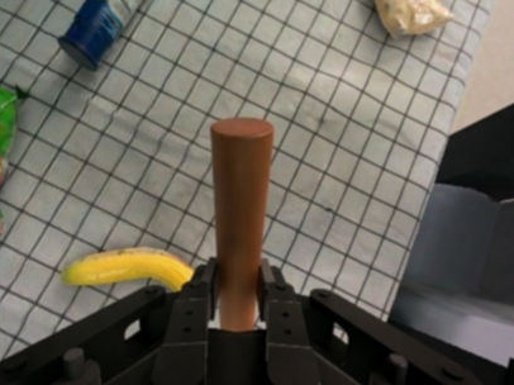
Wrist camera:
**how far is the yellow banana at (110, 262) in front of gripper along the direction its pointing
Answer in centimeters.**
About 14 cm.

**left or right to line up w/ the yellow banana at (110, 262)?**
Left.

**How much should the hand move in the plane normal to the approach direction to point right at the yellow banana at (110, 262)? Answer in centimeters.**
16 cm left, then 5 cm down.

